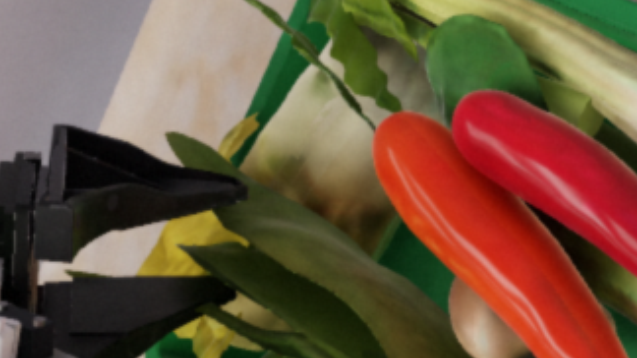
Depth estimate for the green vegetable at (x=372, y=343), please. In centimetres, please.

Roughly 77.1 cm from the viewpoint.

If you stretched a string from the green vegetable at (x=372, y=343) straight to the red chili pepper at (x=525, y=158), how long would it be (centimetres)?

Approximately 13.2 cm.

Checking: how far is the red chili pepper at (x=525, y=158) from my camera right now (centimetres)?

67.6 cm, roughly.

Find the distance between the surface at (x=317, y=75) and the camera. In centimetres, please.

82.1 cm or so.

How far do you reckon the surface at (x=610, y=83) is from the surface at (x=604, y=0) (centimetres)?

Close to 3.9 cm.

